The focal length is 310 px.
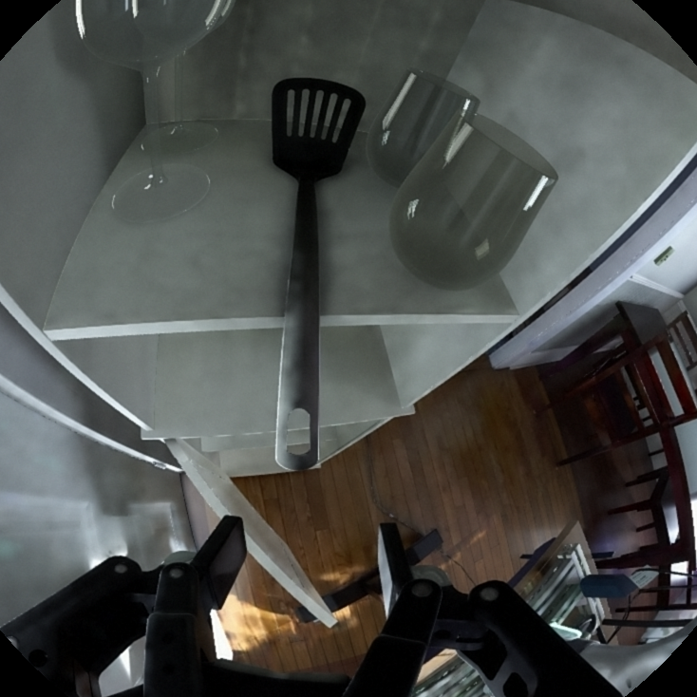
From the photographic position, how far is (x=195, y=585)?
2.45 inches

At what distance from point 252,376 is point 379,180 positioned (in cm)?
29.2

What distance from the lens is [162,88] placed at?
207 mm

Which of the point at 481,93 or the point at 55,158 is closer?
the point at 55,158

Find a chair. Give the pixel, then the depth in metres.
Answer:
(620,415), 1.209 metres

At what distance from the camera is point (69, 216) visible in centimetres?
13.7

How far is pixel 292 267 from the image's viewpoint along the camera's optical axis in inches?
6.86

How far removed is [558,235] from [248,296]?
0.223m

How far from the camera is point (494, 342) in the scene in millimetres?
272

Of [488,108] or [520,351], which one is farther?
[520,351]

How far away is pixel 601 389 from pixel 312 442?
68.82 inches

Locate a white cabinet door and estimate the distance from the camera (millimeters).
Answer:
[216, 503], 327 millimeters

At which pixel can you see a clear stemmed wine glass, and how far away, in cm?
(167, 182), 18.6 cm

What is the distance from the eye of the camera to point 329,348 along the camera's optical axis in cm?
45.8

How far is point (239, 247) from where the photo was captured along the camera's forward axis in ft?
0.603

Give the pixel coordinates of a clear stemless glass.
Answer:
(498, 174)

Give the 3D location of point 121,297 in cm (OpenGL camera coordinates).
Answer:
(-13.3, 2.9, -14.5)

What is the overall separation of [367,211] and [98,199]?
229mm

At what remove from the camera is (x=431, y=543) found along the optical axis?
3.371ft

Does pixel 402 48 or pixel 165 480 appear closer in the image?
pixel 402 48

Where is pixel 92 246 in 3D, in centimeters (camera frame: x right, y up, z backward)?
(-17.6, 7.0, -15.3)
